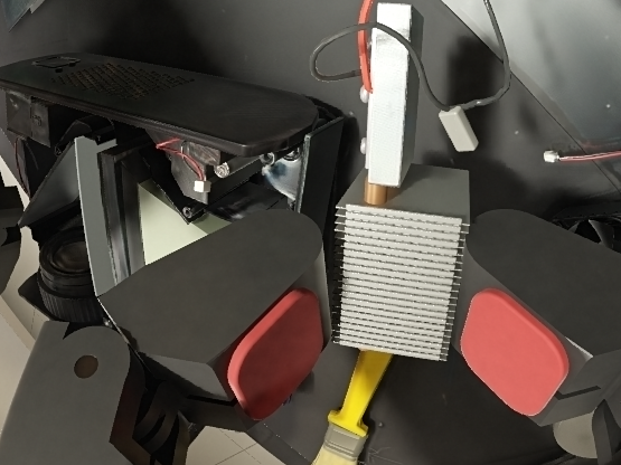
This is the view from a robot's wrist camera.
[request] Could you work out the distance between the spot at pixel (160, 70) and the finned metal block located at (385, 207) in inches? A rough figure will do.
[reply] 7
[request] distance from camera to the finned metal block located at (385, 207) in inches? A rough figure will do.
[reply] 5
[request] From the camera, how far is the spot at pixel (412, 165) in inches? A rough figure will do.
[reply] 6
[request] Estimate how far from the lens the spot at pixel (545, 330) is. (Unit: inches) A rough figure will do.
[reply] 3
